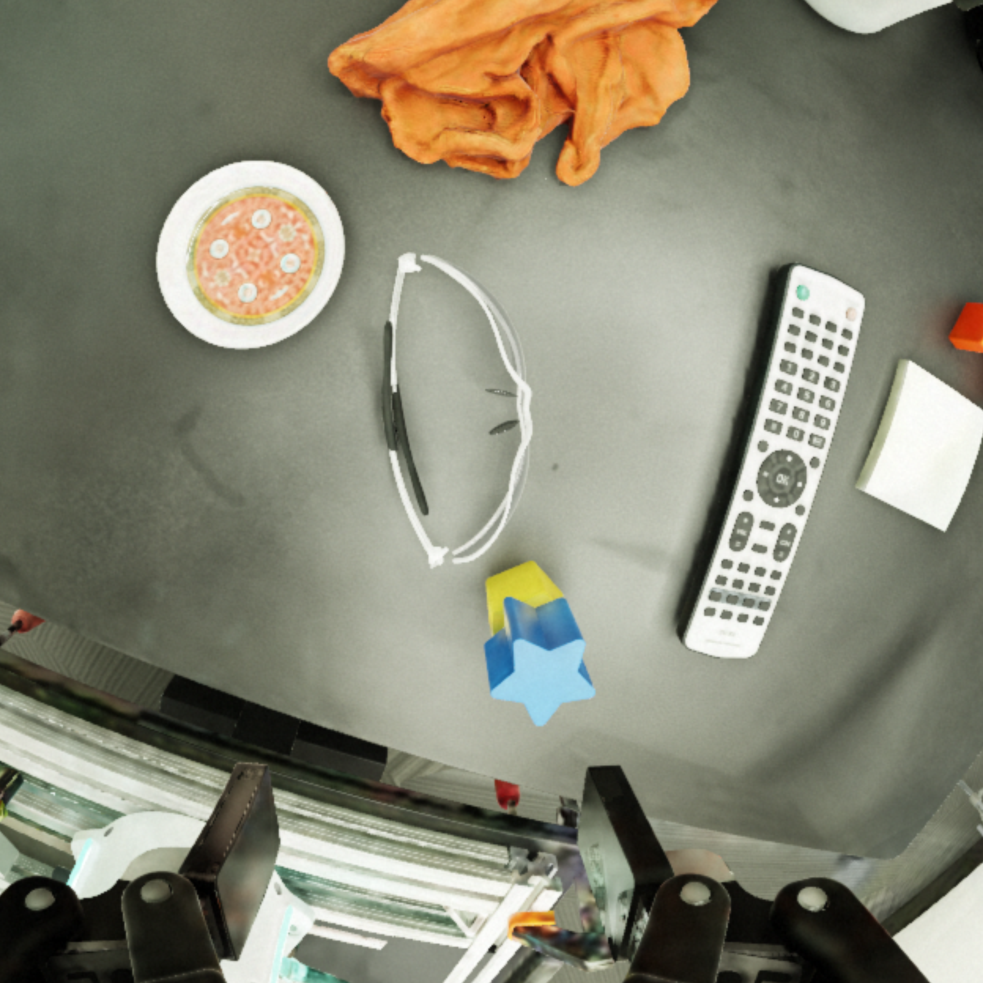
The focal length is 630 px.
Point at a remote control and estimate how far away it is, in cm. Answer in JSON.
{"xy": [767, 448], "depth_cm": 26.6}
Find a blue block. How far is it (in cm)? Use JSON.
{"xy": [555, 638], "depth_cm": 24.7}
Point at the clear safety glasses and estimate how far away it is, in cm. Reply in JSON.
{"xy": [511, 498], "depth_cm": 25.6}
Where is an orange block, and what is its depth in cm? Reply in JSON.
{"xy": [969, 328], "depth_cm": 24.2}
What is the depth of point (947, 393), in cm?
26.2
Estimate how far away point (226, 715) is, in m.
1.09
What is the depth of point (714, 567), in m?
0.29
